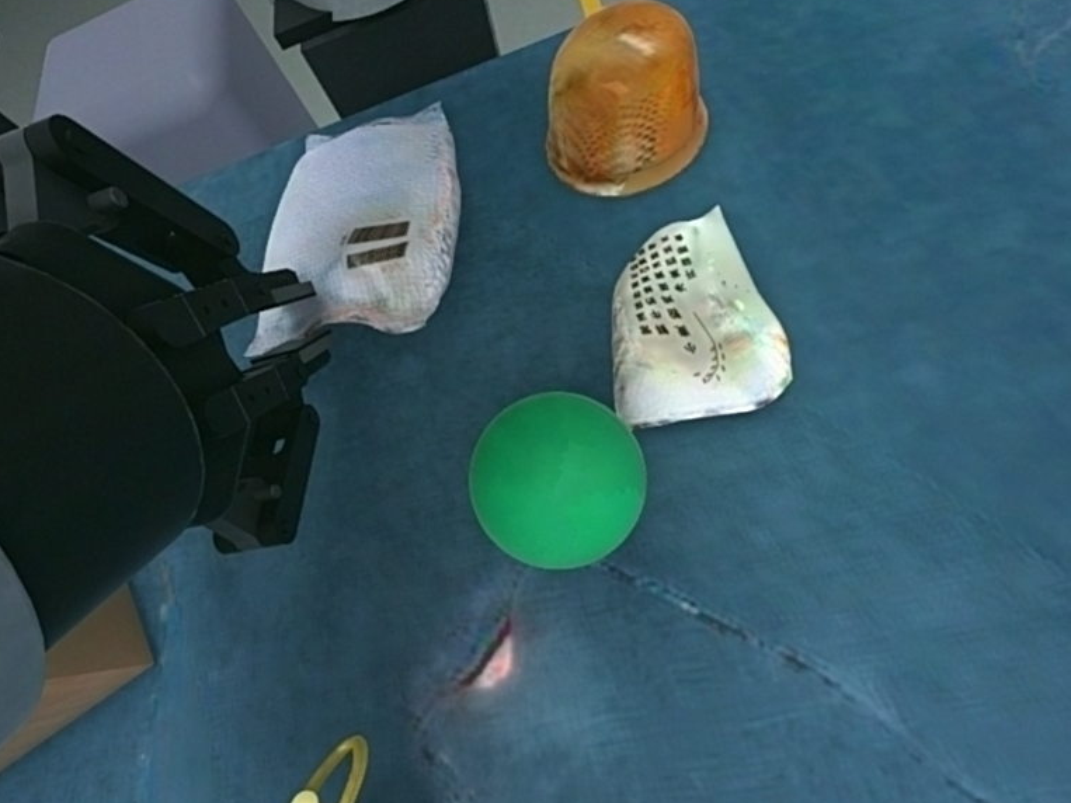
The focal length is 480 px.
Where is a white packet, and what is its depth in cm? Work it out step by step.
Pixel: (698, 346)
Endpoints: (675, 223), (708, 415)
Apparent size = sqrt((708 - 675)^2 + (415 - 223)^2) = 195 px
Actual size ≈ 8.7 cm
Depth = focal length * actual size / apparent size = 480 * 8.7 / 195 = 21.4 cm
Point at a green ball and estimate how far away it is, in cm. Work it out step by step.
Pixel: (571, 456)
Endpoints: (495, 418), (620, 543)
Apparent size = sqrt((620 - 495)^2 + (543 - 418)^2) = 177 px
Actual size ≈ 6.0 cm
Depth = focal length * actual size / apparent size = 480 * 6.0 / 177 = 16.3 cm
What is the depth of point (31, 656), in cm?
7.0
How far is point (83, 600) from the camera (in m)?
0.087
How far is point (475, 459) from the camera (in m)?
0.168
